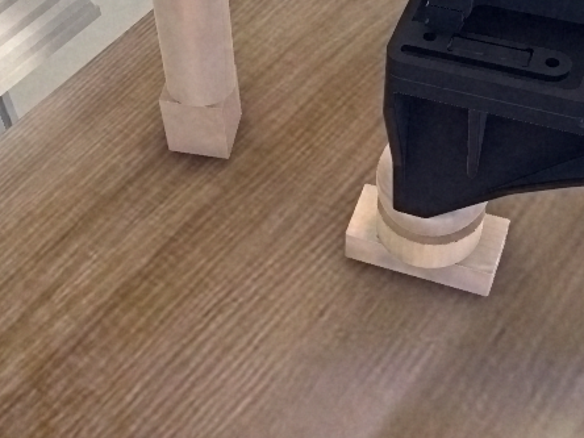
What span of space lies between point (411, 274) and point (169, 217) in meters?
0.11

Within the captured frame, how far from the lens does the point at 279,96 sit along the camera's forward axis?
0.45 meters

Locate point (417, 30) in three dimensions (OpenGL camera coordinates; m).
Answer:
(0.031, 0.047, -0.234)

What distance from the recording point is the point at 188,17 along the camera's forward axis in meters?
0.36

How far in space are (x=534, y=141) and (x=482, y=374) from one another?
12.1 cm

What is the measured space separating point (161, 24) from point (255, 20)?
117 millimetres

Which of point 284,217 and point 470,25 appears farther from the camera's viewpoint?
point 284,217

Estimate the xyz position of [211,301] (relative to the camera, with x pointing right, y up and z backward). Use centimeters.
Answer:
(-3.3, -3.4, -37.2)

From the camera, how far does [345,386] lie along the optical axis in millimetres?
345

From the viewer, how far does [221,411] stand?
34.0 cm

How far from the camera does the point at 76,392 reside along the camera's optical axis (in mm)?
348

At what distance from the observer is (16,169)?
1.386ft

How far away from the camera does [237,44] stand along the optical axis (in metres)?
0.47

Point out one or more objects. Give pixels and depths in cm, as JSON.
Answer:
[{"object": "wooden cube", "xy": [183, 124], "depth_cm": 40.9}, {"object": "wooden cylinder", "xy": [205, 57], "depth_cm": 37.8}]

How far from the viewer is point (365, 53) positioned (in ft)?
1.51

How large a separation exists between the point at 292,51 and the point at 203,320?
161 millimetres
